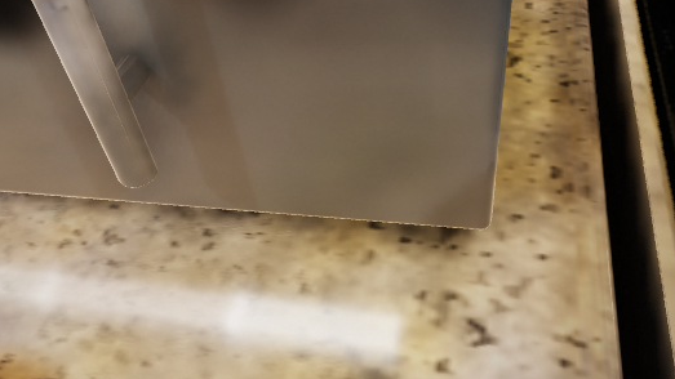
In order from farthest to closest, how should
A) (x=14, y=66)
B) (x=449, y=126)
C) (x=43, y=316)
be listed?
1. (x=43, y=316)
2. (x=14, y=66)
3. (x=449, y=126)

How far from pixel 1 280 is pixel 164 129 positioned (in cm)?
10.1

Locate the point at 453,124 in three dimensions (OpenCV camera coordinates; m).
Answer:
(0.039, -0.022, 0.217)

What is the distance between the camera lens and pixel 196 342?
25.0cm

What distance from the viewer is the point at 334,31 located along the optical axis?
0.653 ft

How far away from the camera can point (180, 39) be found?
21.4 centimetres

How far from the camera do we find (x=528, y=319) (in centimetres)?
24.0

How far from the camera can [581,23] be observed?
1.192ft

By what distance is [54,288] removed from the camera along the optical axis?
275 mm

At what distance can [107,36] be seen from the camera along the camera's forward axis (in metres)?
0.219

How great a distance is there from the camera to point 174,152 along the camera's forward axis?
0.257 m

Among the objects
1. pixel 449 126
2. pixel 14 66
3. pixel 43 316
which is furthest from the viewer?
pixel 43 316

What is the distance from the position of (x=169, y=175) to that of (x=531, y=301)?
5.93 inches

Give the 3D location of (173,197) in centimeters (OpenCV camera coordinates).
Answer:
(-6.9, 0.3, 27.8)

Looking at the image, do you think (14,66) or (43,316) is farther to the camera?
(43,316)

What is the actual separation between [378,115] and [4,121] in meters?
0.152

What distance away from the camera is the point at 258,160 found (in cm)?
25.0

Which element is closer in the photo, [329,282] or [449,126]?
[449,126]

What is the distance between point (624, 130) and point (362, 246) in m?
0.143

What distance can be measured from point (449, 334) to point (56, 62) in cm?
17.2

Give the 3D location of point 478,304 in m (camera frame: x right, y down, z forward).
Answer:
(0.053, 0.043, 0.247)

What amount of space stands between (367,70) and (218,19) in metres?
0.050

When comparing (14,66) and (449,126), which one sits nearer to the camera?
(449,126)
